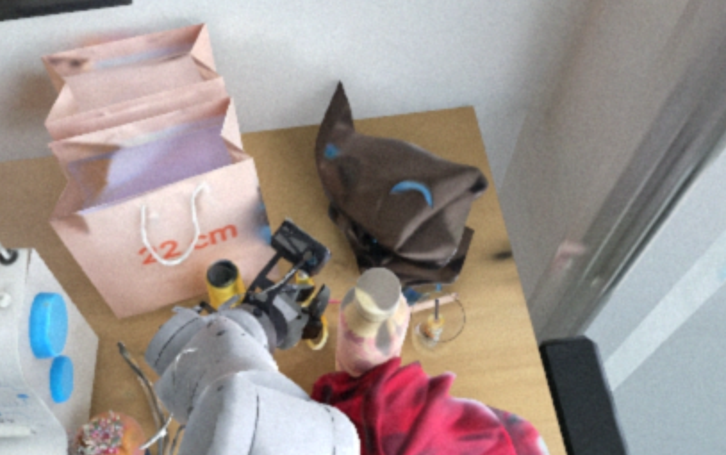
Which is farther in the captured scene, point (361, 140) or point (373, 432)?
point (361, 140)

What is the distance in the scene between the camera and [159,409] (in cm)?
103.7

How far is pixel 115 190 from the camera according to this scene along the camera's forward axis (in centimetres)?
94.2

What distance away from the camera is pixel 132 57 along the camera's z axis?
40.82 inches

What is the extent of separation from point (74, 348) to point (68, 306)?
57mm

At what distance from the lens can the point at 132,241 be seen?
3.194 ft

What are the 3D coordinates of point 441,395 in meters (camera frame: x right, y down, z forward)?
(0.087, 0.186, 0.929)

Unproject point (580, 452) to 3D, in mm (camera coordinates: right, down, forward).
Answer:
(278, 288, 1079)

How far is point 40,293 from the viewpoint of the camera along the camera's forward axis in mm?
861

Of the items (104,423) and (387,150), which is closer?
(104,423)

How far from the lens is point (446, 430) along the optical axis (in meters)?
0.911

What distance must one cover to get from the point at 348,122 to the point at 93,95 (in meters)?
0.348

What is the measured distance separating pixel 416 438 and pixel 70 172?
51.5cm

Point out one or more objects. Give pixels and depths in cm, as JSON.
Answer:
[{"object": "dark brown crumpled material", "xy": [421, 239], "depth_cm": 109.3}, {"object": "pink paper bags", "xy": [129, 179], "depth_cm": 94.9}]

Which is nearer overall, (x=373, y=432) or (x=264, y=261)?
(x=373, y=432)

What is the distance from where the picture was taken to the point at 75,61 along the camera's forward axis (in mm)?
1014

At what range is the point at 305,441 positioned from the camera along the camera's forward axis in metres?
0.559

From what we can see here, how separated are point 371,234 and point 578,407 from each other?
13.92 inches
